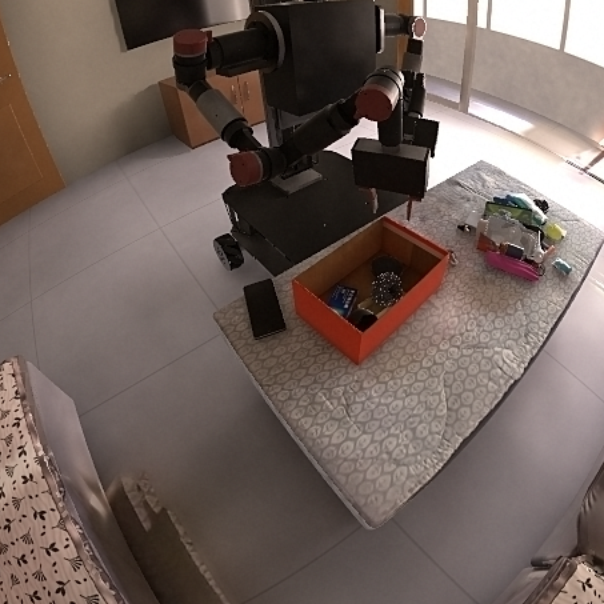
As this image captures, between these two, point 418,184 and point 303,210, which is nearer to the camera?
point 418,184

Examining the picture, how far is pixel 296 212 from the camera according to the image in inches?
46.20

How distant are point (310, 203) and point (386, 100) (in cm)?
80.0

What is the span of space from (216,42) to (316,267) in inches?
22.33

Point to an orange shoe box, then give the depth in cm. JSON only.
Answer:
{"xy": [359, 259], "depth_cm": 83.2}

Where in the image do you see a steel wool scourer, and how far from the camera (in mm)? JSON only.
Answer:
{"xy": [388, 284], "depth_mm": 728}

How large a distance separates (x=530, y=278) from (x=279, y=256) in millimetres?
850

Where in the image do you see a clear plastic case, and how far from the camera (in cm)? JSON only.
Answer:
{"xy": [516, 238], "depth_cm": 82.6}

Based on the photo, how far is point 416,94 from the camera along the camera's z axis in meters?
0.785

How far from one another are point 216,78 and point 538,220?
2118 millimetres

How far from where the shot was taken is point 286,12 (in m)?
0.618

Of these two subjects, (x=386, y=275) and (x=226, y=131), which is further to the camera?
(x=386, y=275)

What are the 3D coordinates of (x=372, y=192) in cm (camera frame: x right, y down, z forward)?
(14.3, -21.8, 68.0)

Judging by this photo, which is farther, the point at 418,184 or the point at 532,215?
the point at 532,215

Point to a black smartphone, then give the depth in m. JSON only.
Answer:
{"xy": [267, 314], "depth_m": 0.767}

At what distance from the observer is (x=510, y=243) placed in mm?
801

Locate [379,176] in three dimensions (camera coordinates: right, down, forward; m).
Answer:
(0.145, -0.231, 0.620)

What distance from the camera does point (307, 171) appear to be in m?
1.322

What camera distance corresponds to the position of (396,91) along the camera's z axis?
427 mm

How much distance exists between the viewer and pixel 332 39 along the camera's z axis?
0.722 meters

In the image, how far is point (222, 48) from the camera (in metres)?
0.628
